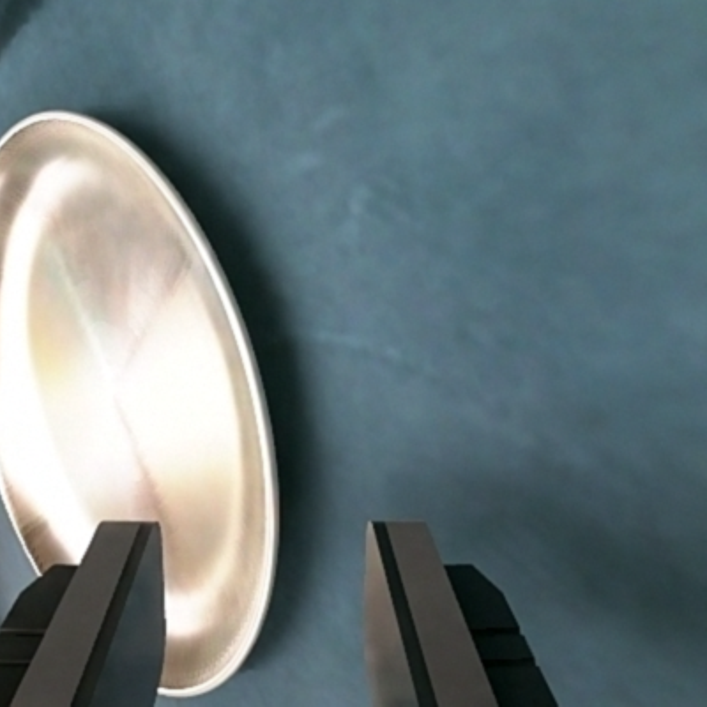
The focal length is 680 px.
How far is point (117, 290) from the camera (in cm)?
16.6
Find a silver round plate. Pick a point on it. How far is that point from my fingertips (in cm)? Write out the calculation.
Where the fingertips would meet: at (263, 619), depth: about 8.1 cm
Silver round plate: at (122, 304), depth: about 16.5 cm
Ahead = object depth - fingertip depth = 16.5 - 8.1 = 8.4 cm
Right of the fingertips: about -3.7 cm
Down from the fingertips: about -3.5 cm
Distance = sqrt(ahead^2 + right^2 + down^2) = sqrt(8.4^2 + (-3.7)^2 + (-3.5)^2) = 9.8 cm
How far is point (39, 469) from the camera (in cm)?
21.3
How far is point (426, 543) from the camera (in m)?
0.08
